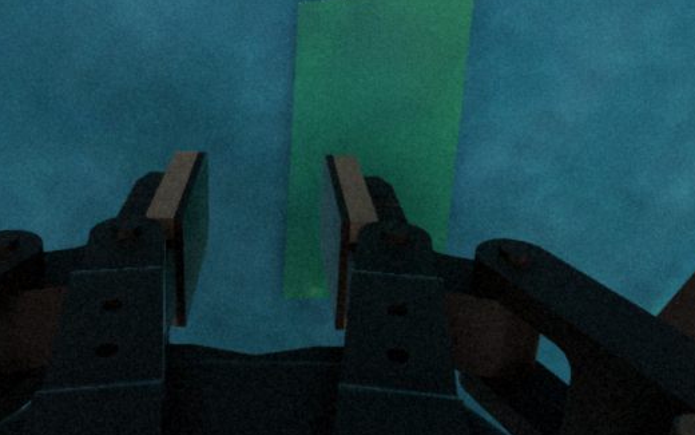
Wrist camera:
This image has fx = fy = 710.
1. What's nearer the camera in this picture, pixel (471, 71) or pixel (154, 404)?
pixel (154, 404)
2. Please tell me the depth of pixel (317, 117) as seen from the camera.
roughly 188 mm
3. how far away is pixel (78, 101) from pixel (193, 154)
roughly 55 mm
4. Camera-to-pixel (559, 76) range?
roughly 190 mm
5. Tell me the depth offset from pixel (78, 101) to pixel (199, 315).
roughly 31 mm
6. Find the distance between pixel (317, 117) and pixel (559, 76).
roughly 65 mm
7. How far into the scene is pixel (193, 154), counting from the camera?
roughly 149 mm
